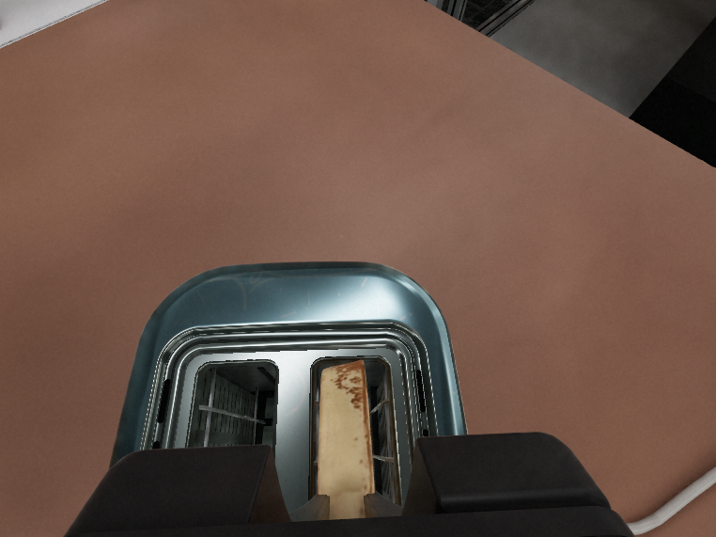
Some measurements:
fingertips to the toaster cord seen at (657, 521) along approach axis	9.4 cm.
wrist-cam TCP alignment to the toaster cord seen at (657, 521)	Right: 24.7 cm; down: 15.9 cm.
